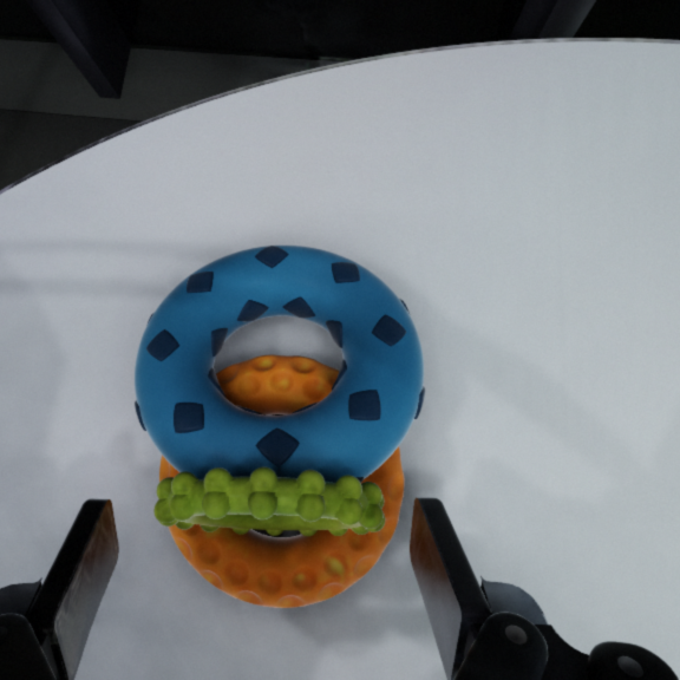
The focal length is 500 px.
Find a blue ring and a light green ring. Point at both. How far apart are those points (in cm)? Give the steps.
Blue ring: pixel (364, 419), depth ≈ 14.0 cm
Light green ring: pixel (210, 498), depth ≈ 12.1 cm
Gap in the image plane ≈ 4.4 cm
Depth gap = 14.0 − 12.1 = 1.9 cm
Total distance = √(gap in the image plane² + depth gap²) = √(4.4² + 1.9²) = 4.8 cm
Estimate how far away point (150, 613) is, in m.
0.19
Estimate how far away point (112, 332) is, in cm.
20.9
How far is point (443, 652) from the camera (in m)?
0.12
